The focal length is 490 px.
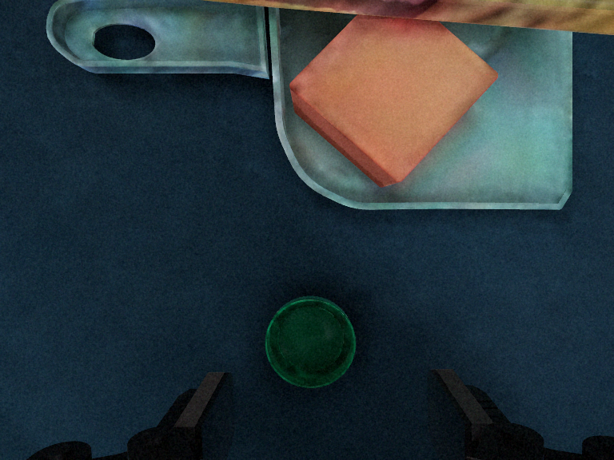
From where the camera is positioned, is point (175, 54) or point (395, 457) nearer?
point (175, 54)

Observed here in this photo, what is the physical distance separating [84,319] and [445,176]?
0.171m

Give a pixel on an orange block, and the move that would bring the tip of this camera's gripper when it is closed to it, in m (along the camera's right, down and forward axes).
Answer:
[426,83], offset (0.033, -0.101, 0.013)

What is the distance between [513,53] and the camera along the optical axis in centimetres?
20.4

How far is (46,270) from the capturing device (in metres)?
0.216

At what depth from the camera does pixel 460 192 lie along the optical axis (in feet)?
0.682

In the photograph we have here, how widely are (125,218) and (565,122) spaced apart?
0.635ft

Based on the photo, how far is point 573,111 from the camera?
20.7cm

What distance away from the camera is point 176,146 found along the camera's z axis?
211 millimetres

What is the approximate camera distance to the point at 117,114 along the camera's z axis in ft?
0.691

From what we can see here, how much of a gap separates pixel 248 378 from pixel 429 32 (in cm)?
15.8

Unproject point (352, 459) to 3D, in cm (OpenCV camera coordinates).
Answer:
(2.1, 10.4, 21.9)

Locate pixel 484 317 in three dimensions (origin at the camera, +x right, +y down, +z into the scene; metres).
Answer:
(0.078, 0.039, 0.214)

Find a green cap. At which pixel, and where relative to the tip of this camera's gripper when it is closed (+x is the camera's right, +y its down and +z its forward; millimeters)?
[297, 354], offset (-11, 2, 67)

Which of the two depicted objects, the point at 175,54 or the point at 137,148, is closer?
the point at 175,54

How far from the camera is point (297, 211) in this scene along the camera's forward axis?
212 mm

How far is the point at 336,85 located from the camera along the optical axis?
0.161 metres

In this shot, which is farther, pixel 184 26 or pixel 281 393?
pixel 281 393

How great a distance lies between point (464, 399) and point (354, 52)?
0.111m
